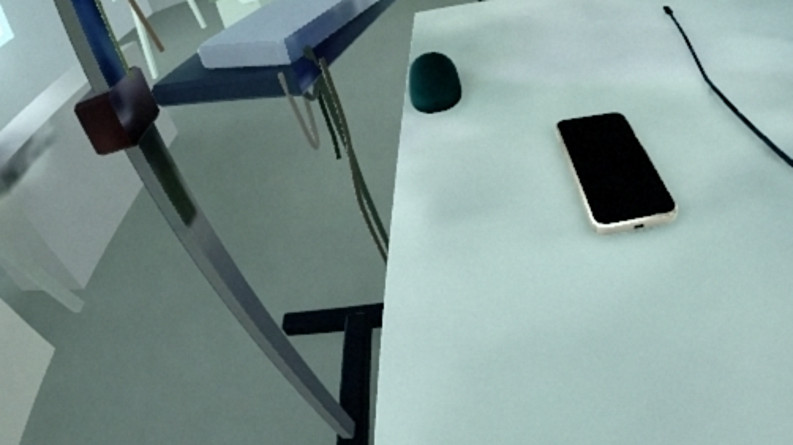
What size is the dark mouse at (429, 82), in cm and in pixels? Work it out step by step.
Real span ≈ 6.3 cm
Endpoints: (407, 82), (460, 82)
Span in pixels = 460 − 407 = 53 px
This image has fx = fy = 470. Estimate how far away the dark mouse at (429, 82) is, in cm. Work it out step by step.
Distance from the camera = focal length × real span / span in pixels = 470 × 6.3 / 53 = 55.9 cm
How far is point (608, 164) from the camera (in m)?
0.392
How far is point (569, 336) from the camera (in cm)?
28.5
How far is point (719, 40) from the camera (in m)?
0.574
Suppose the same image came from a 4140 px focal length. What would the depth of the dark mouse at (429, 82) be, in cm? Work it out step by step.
Distance from the camera = focal length × real span / span in pixels = 4140 × 6.3 / 53 = 492.1 cm
